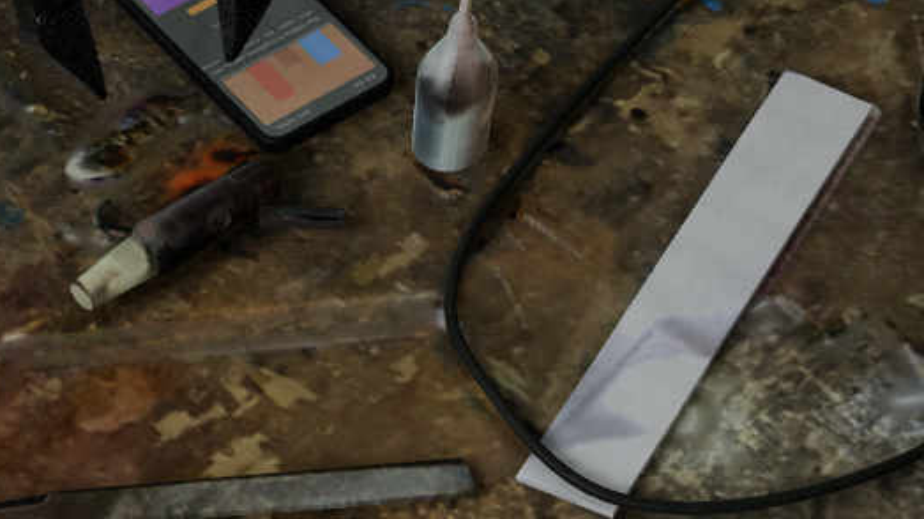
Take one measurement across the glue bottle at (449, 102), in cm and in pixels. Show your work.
Physical size: about 3.8 cm
Endpoints: (415, 99), (492, 106)
Size in pixels = sqrt((492 - 415)^2 + (106 - 99)^2) = 77 px
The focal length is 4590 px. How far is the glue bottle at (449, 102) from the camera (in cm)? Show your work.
Distance from the camera = focal length * physical size / size in pixels = 4590 * 3.8 / 77 = 226.5 cm
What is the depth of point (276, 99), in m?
2.276
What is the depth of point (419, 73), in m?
2.230
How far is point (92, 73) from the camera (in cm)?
218.3
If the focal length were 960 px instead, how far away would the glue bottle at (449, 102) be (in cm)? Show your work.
Distance from the camera = focal length * physical size / size in pixels = 960 * 3.8 / 77 = 47.4 cm
